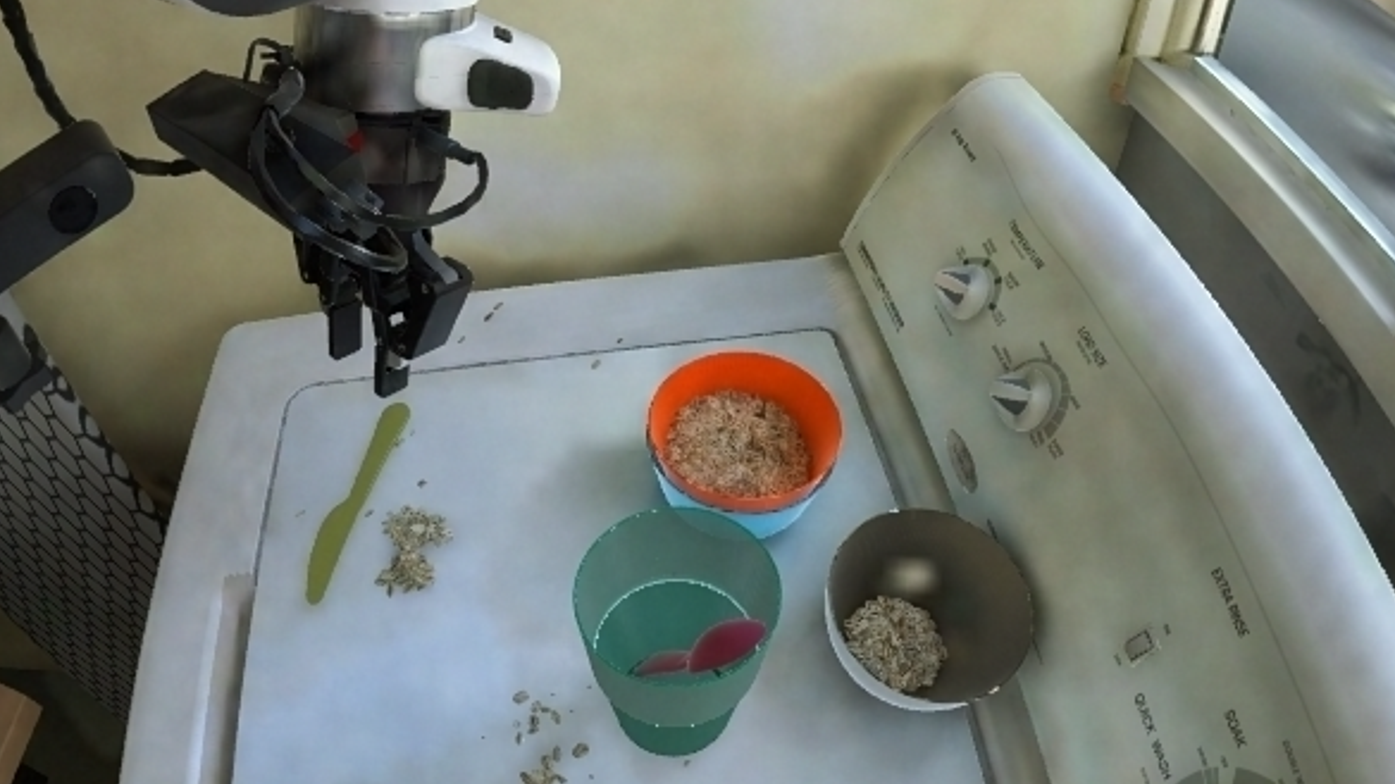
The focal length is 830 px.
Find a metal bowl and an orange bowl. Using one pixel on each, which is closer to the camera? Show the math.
Metal bowl: at (933, 558), depth ≈ 46.4 cm
Orange bowl: at (747, 377), depth ≈ 54.4 cm
Compare the depths: 46.4 < 54.4
Closer to the camera: metal bowl
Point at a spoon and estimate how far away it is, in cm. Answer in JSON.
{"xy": [730, 646], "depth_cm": 31.2}
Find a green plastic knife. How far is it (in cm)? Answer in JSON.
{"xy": [325, 544], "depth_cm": 52.7}
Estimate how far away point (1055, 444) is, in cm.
42.3
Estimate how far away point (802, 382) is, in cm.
52.3
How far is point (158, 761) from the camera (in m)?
0.432
